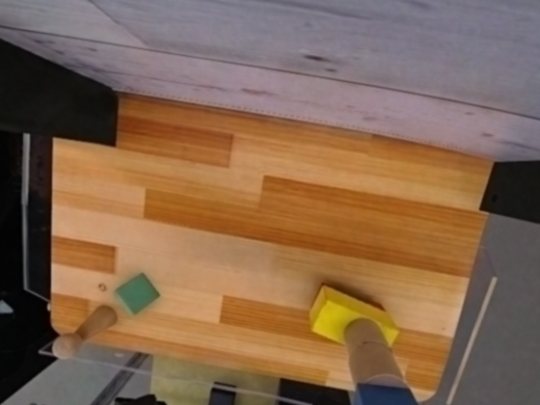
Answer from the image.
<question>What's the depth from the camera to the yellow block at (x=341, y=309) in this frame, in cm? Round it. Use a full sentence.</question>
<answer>Measured from the camera, the yellow block at (x=341, y=309) is 21 centimeters away.</answer>
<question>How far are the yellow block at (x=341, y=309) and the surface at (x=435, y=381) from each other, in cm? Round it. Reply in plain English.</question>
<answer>Straight-line distance, the yellow block at (x=341, y=309) to the surface at (x=435, y=381): 16 centimeters.</answer>
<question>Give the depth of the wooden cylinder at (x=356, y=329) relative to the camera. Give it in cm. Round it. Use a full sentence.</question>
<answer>From the look of it, the wooden cylinder at (x=356, y=329) is 19 centimeters from the camera.</answer>
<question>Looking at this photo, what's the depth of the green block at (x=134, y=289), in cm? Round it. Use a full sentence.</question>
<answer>From the look of it, the green block at (x=134, y=289) is 27 centimeters from the camera.</answer>
